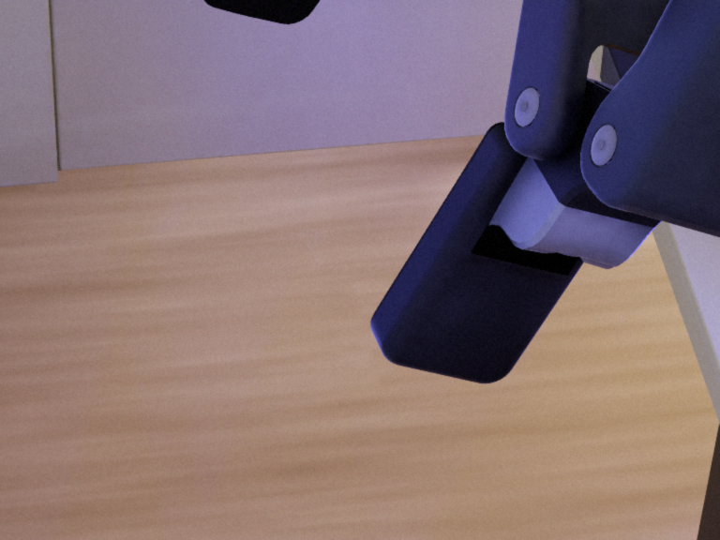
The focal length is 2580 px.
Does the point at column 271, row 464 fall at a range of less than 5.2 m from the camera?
Yes

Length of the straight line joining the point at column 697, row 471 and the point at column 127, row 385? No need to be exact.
0.5 m

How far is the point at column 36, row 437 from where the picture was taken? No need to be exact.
2.1 m

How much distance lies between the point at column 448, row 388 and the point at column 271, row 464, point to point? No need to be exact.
0.2 m

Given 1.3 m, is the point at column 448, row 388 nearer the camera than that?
No

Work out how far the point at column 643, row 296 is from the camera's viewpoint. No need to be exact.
2.3 m

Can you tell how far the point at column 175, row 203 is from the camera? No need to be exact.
2.4 m

